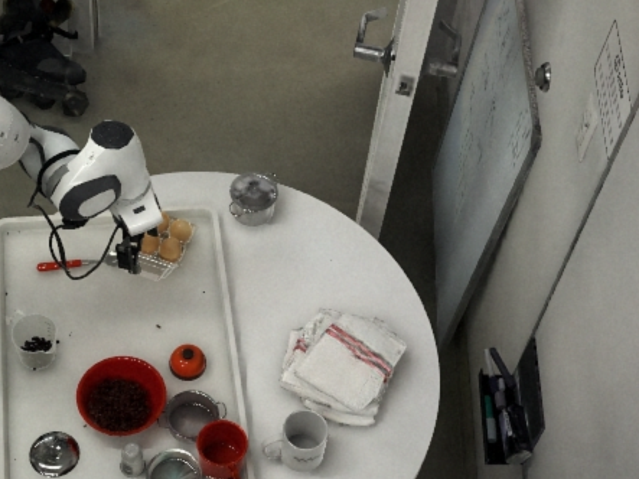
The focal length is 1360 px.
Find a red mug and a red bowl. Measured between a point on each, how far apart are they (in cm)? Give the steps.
Red mug: at (217, 442), depth ≈ 249.4 cm
Red bowl: at (150, 374), depth ≈ 251.7 cm
Offset in the image plane ≈ 17.4 cm
Depth offset = 251.7 - 249.4 = 2.3 cm
Straight-line distance = sqrt(offset in the image plane^2 + depth offset^2) = sqrt(17.4^2 + 2.3^2) = 17.6 cm
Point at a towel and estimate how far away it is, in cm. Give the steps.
Location: (348, 375)
Edges: (313, 334), (388, 377)
Apparent span = sqrt((388 - 313)^2 + (377 - 334)^2) = 86 px
Real span ≈ 16.2 cm
Distance from the camera = focal length * real span / apparent span = 1360 * 16.2 / 86 = 256.2 cm
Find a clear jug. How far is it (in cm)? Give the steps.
Location: (28, 326)
Edges: (25, 313), (47, 366)
Apparent span = sqrt((47 - 25)^2 + (366 - 313)^2) = 57 px
Real span ≈ 10.9 cm
Distance from the camera = focal length * real span / apparent span = 1360 * 10.9 / 57 = 260.1 cm
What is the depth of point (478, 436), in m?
3.223
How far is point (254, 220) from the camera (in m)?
2.764
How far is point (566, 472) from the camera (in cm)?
242.5
